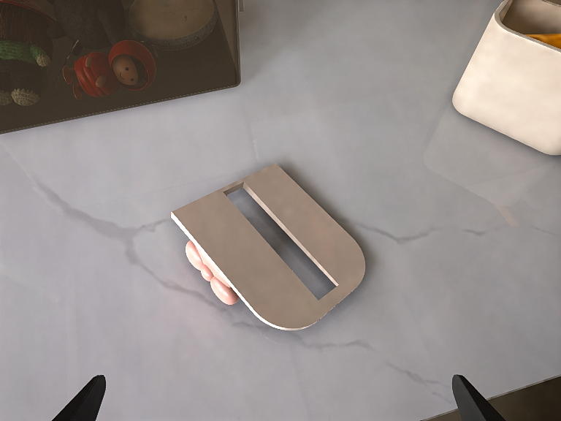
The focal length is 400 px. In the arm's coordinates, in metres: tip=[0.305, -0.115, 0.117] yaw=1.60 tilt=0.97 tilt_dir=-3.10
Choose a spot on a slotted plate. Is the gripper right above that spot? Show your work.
Slotted plate: pixel (278, 293)
Where the gripper would land: (282, 393)
Error right in the picture ≈ -0.002 m
Error up in the picture ≈ 0.067 m
Picture right, in the arm's axes = (cos(yaw), sin(yaw)) = (cos(1.60), sin(1.60)) = (-0.029, 1.000)
Picture up, in the arm's axes = (-sin(yaw), cos(yaw)) = (-1.000, -0.029)
Move = error right × picture right + error up × picture up = -0.002 × (-0.029, 1.000) + 0.067 × (-1.000, -0.029) = (-0.067, -0.004) m
New position = tip + move = (0.305, -0.115) + (-0.067, -0.004) = (0.238, -0.119) m
Length of the move = √((-0.067)² + (-0.004)²) = 0.067 m
Lined up (within 0.02 m)? 0.067 ≥ 0.02, so no
